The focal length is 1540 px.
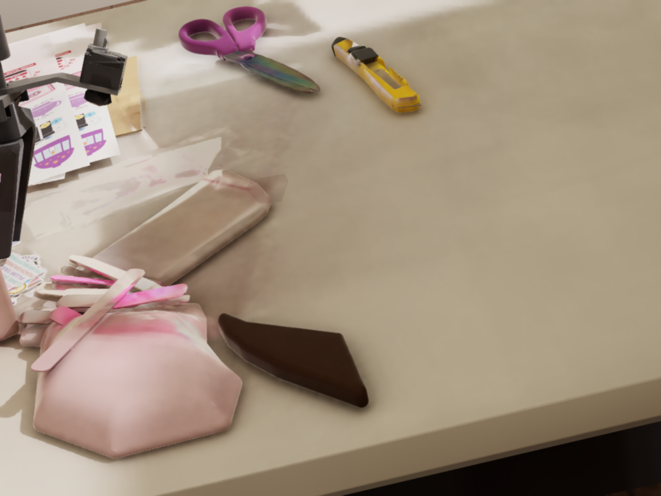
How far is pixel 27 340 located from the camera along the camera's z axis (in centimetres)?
92.8

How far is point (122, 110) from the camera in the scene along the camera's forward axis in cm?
120.0

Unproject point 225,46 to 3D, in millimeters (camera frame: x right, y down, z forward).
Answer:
(-85, -163, 1246)

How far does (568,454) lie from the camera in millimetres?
1691

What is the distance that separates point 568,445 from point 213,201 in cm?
77.6

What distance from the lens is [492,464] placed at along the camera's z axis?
168.9cm

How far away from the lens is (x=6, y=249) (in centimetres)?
97.5

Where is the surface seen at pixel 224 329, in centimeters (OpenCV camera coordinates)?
(-6.0, 4.7, 87.9)

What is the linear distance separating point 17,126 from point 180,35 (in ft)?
1.160

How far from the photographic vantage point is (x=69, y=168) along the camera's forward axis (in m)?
1.112

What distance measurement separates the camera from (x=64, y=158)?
112.4 centimetres

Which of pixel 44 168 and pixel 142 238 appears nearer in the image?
pixel 142 238

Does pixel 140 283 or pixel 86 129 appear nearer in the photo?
pixel 140 283

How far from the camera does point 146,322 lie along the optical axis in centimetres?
88.5

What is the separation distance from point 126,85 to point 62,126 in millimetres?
90

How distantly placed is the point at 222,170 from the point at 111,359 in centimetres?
24.3

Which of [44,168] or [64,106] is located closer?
[44,168]
